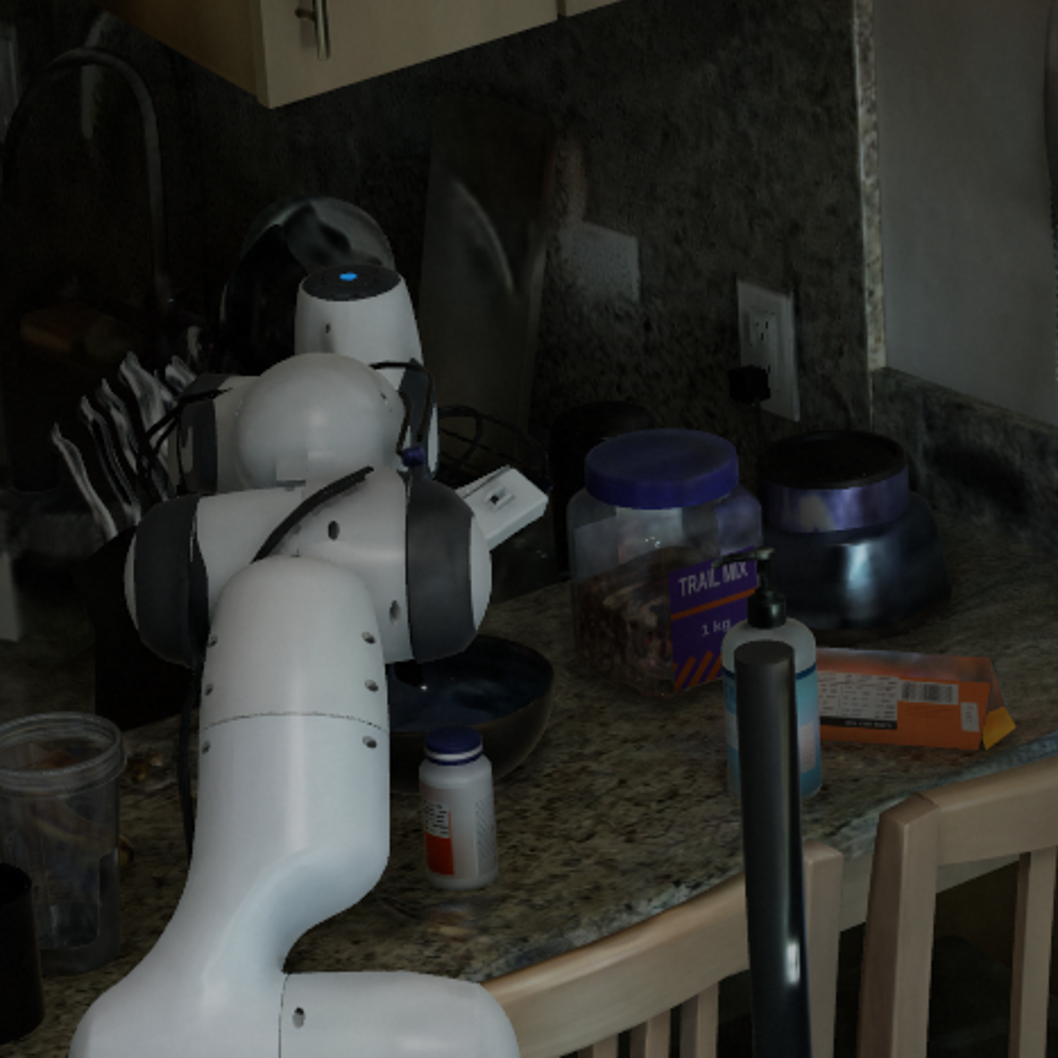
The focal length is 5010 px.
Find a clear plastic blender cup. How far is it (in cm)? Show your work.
Pixel: (75, 857)
Edges: (30, 713), (119, 949)
Size in the image = √((119 − 30)² + (949 − 713)²) = 252 px
Real size ≈ 17.0 cm
Depth = focal length × real size ÷ size in the image = 5010 × 17.0 ÷ 252 = 338.0 cm
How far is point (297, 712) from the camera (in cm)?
284.5
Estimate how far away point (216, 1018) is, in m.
2.80
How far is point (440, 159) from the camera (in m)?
4.42
